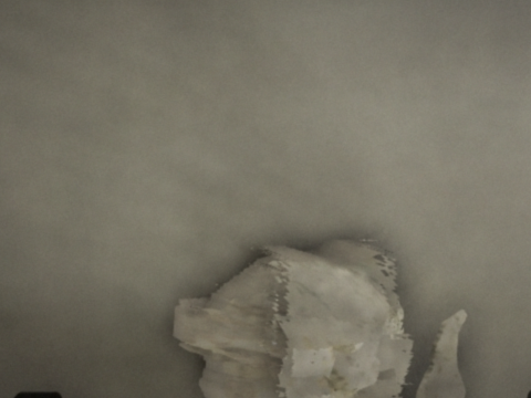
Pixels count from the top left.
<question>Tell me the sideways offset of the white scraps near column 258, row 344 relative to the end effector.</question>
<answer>Left by 0.009 m</answer>
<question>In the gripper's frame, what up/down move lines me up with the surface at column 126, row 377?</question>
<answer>Down by 0.012 m</answer>
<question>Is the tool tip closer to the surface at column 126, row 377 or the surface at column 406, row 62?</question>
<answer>The surface at column 126, row 377</answer>
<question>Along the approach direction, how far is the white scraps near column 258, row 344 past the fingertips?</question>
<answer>Around 0.007 m</answer>
